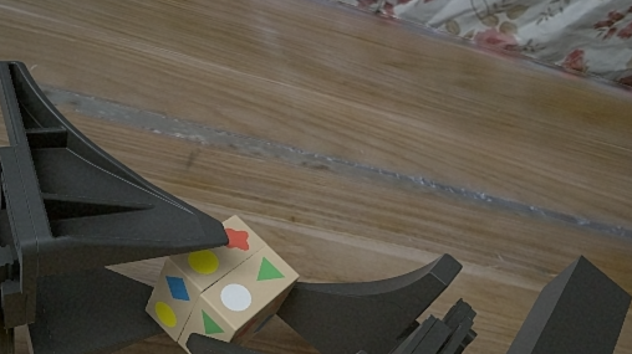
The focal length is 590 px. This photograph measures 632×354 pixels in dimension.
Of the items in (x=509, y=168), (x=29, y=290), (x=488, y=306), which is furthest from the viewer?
(x=509, y=168)

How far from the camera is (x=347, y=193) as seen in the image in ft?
1.75

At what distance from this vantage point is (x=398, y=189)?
549mm

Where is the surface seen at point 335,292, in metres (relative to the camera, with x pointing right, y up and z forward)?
(0.010, -0.060, 0.303)

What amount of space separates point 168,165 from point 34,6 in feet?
0.77

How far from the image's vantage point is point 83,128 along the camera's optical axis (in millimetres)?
515

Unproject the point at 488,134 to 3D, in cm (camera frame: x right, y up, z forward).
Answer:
(18.6, 4.6, 62.8)

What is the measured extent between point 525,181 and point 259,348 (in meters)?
0.33

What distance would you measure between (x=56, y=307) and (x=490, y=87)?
532mm

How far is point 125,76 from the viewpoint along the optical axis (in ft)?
1.85

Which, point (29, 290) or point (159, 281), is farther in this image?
point (159, 281)

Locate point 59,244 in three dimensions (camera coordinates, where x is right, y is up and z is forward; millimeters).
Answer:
(-93, -25, 221)

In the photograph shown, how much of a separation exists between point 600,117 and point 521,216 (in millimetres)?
225

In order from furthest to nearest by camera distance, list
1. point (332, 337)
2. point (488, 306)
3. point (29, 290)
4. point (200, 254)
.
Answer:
point (488, 306)
point (332, 337)
point (200, 254)
point (29, 290)

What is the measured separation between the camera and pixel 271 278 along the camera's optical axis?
0.30 meters

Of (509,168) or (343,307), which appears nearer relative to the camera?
(343,307)

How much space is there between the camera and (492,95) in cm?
67.5

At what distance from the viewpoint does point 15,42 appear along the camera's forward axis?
1.842 ft

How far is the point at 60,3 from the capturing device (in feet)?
2.00

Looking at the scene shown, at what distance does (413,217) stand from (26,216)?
1.201 ft

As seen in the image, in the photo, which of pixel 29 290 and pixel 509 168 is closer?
pixel 29 290

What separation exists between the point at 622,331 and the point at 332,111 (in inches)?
13.24

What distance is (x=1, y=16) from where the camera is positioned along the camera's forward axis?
0.58 m
